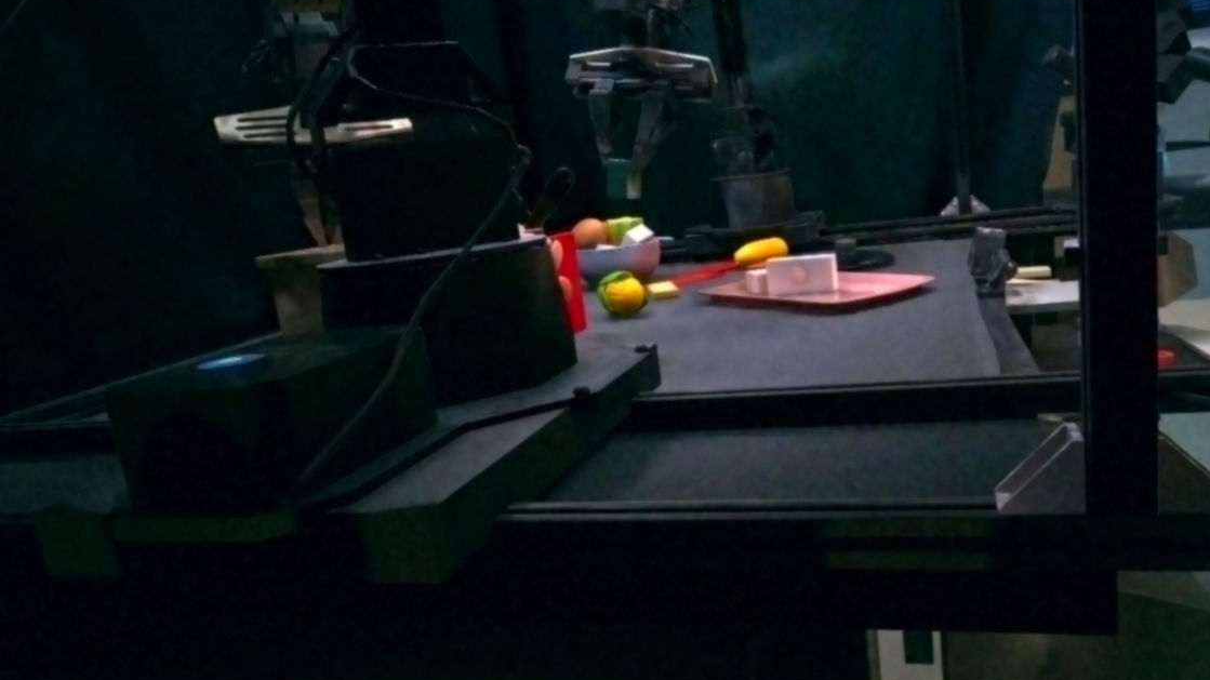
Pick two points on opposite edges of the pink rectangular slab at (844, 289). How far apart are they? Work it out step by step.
True size ≈ 21.2 cm
Edges: (720, 301), (927, 282)
Apparent size = √((927 − 720)² + (301 − 282)²) = 208 px
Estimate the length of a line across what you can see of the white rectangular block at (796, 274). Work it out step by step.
True size ≈ 7.3 cm
Edges: (766, 277), (836, 272)
Apparent size = √((836 − 766)² + (277 − 272)²) = 70 px
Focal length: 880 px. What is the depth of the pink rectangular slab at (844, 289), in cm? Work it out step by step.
Depth = focal length × true size / apparent size = 880 × 21.2 / 208 = 89.7 cm
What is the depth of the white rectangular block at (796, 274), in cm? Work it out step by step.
Depth = focal length × true size / apparent size = 880 × 7.3 / 70 = 91.8 cm
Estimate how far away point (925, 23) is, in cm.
139.1
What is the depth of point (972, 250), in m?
0.897
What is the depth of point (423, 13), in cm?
45.2
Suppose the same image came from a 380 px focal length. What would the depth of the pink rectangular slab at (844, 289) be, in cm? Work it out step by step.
Depth = focal length × true size / apparent size = 380 × 21.2 / 208 = 38.7 cm
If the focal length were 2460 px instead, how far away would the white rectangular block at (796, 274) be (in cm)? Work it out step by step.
Depth = focal length × true size / apparent size = 2460 × 7.3 / 70 = 256.5 cm
